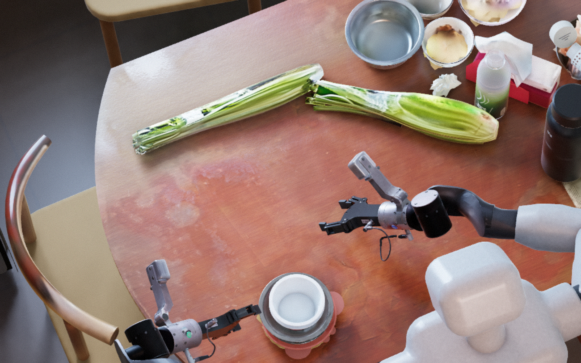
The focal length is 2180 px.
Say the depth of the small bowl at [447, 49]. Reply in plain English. 15.3 ft or so.
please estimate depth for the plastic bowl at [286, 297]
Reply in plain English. 14.6 ft from the camera.
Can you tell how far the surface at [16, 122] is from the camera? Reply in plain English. I'd estimate 18.2 ft.
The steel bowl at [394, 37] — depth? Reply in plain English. It's roughly 15.5 ft from the lens.
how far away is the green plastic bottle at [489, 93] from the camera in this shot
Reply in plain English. The green plastic bottle at [489, 93] sits about 14.8 ft away.
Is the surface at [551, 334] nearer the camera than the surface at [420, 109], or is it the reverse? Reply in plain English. That would be the surface at [551, 334].
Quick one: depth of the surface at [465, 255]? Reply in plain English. About 12.5 ft from the camera.
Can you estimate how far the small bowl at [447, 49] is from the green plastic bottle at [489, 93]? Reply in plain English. My estimate is 0.7 ft.
